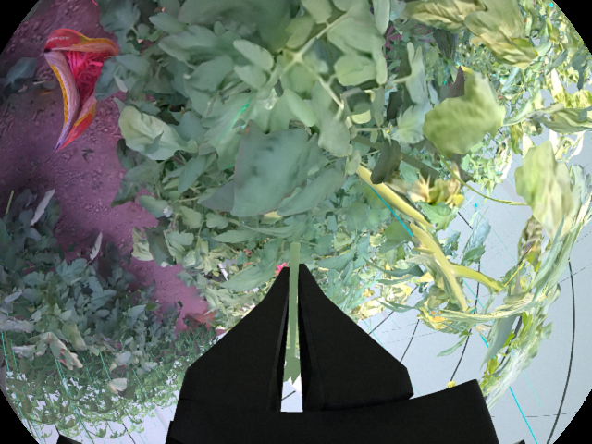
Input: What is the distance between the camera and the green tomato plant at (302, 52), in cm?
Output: Depth: 19.5 centimeters.
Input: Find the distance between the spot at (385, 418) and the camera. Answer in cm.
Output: Maybe 3.2 centimeters.
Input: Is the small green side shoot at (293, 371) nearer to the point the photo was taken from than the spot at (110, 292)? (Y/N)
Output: Y.
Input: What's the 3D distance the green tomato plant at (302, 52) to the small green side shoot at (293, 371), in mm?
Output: ~264 millimeters
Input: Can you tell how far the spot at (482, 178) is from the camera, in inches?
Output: Its depth is about 18.7 inches.
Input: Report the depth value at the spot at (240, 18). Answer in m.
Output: It's roughly 0.169 meters from the lens.
